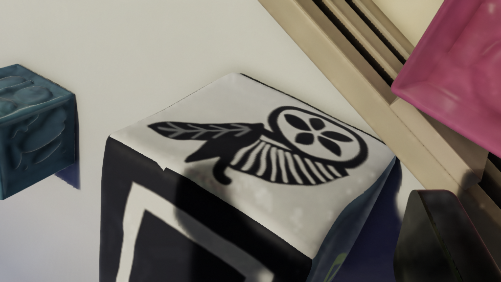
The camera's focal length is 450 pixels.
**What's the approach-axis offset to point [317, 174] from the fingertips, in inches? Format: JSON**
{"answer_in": 1.9}

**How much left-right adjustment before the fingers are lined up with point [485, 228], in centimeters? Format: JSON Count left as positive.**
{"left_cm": -7.6}

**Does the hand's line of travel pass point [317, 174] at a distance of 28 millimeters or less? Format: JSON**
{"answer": false}

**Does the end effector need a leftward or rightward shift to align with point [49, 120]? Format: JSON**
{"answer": "left"}

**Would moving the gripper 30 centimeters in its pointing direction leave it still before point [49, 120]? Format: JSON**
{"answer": false}

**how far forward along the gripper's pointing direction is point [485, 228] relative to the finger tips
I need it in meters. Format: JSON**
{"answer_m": 0.016}

